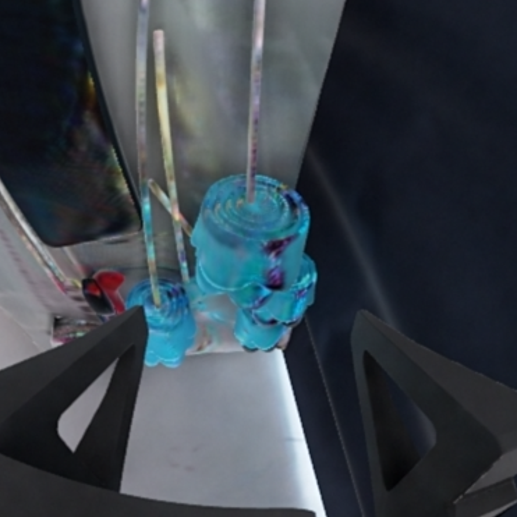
Seen from the gripper's frame, the fingertips reach the turquoise rose at [254, 215] by moving 0.001 m to the right, 0.020 m up and 0.050 m forward.
The straight-line distance between the gripper tips and the long thin stick at [165, 133] is 0.094 m.
Measured from the fingertips, the spot at pixel [116, 259] is 0.144 m away.
